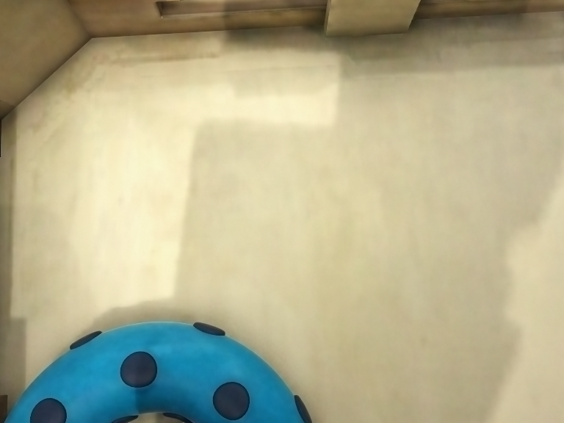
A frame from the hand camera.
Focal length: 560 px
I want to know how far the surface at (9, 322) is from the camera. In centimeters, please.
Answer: ~18.5 cm
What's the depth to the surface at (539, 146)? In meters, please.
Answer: ~0.197 m
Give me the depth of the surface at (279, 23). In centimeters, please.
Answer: ~20.3 cm
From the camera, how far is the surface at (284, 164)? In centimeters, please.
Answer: ~19.6 cm
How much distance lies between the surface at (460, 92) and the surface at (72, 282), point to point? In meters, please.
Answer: ~0.151 m
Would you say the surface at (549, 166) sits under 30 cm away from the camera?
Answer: yes
